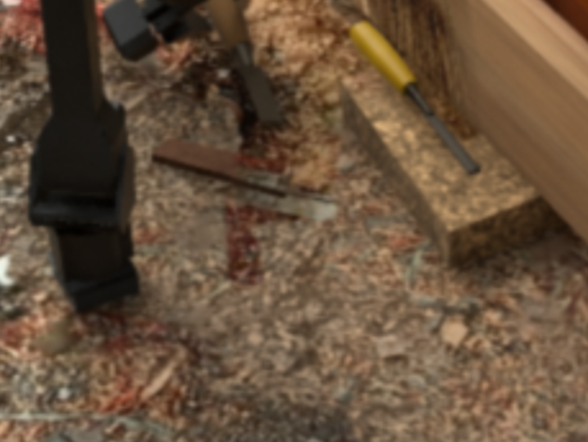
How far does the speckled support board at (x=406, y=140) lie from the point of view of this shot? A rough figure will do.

2.3 m.

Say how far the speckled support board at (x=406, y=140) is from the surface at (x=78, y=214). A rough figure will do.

0.3 m.

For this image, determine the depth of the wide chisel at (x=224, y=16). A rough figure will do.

2.5 m.

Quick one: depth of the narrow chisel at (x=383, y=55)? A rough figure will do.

2.4 m.

